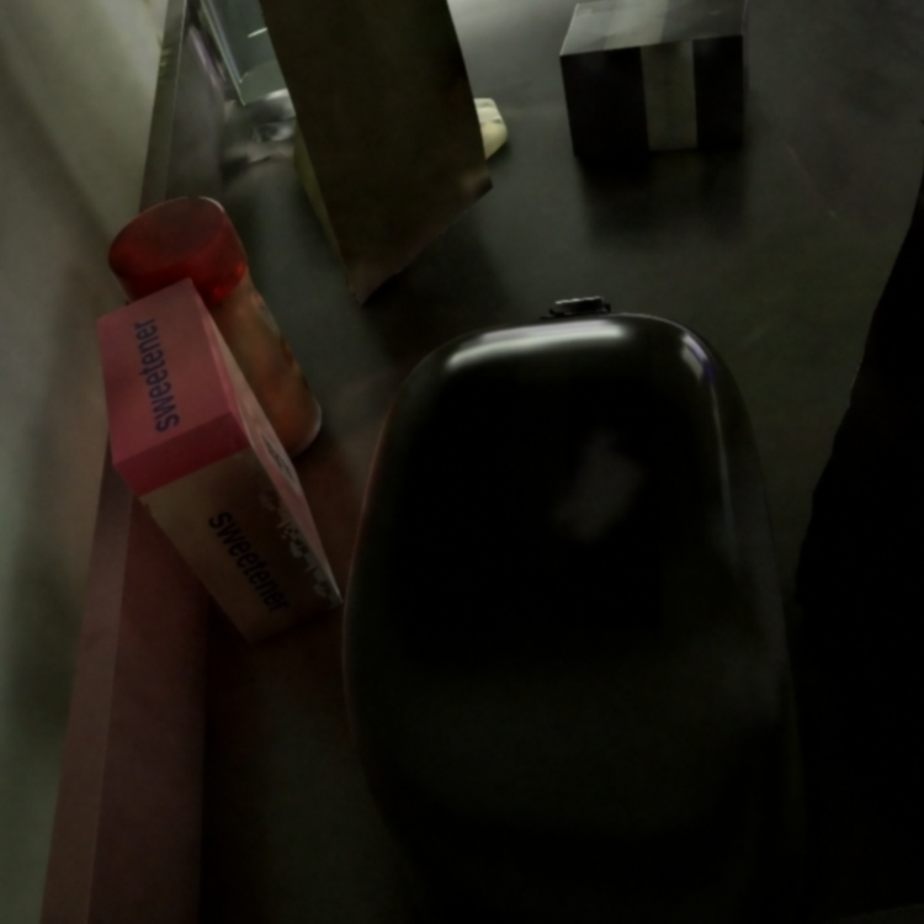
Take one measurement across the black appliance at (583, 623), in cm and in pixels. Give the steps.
Physical size ≈ 14.5 cm
Edges: (342, 654), (780, 599)
Size in the image = √((780 − 342)² + (654 − 599)²) = 441 px
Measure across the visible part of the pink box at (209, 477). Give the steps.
Physical size ≈ 19.9 cm
Edges: (118, 310), (291, 626)
Size in the image = √((291 − 118)² + (626 − 310)²) = 360 px
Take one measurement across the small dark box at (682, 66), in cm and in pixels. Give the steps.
Physical size ≈ 13.2 cm
Edges: (563, 76), (748, 62)
Size in the image = √((748 − 563)² + (76 − 62)²) = 186 px
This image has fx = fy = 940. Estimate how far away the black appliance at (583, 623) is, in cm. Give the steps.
Depth = focal length × physical size ÷ size in the image = 940 × 14.5 ÷ 441 = 30.9 cm
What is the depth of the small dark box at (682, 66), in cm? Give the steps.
Depth = focal length × physical size ÷ size in the image = 940 × 13.2 ÷ 186 = 66.7 cm
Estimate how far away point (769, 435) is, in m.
0.541
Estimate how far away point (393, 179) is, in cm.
65.2
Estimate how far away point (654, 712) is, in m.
0.283
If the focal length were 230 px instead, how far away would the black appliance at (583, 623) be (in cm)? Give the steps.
Depth = focal length × physical size ÷ size in the image = 230 × 14.5 ÷ 441 = 7.6 cm
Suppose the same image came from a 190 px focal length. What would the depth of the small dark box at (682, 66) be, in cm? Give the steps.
Depth = focal length × physical size ÷ size in the image = 190 × 13.2 ÷ 186 = 13.5 cm
